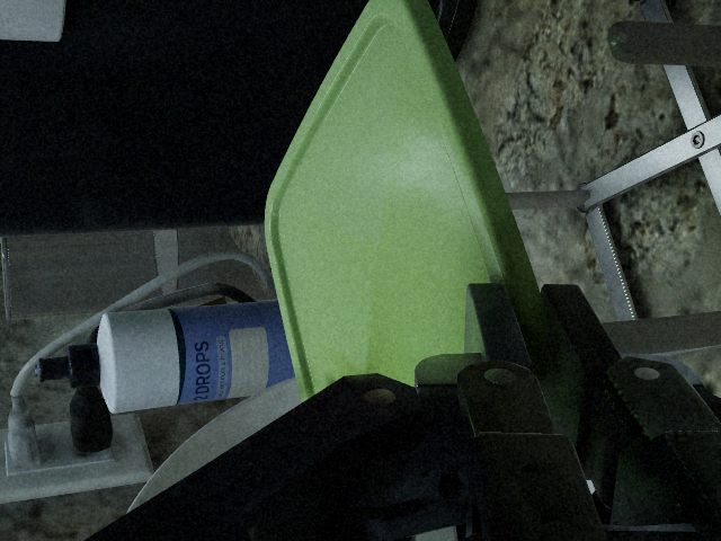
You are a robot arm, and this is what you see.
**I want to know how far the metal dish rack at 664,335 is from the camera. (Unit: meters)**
0.255 m

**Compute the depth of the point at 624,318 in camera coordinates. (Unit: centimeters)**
33.8 cm

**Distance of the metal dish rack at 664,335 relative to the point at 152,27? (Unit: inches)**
10.8 in

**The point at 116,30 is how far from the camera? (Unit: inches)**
15.8 in

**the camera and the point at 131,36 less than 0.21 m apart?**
no

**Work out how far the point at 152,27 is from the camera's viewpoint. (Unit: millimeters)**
405 mm

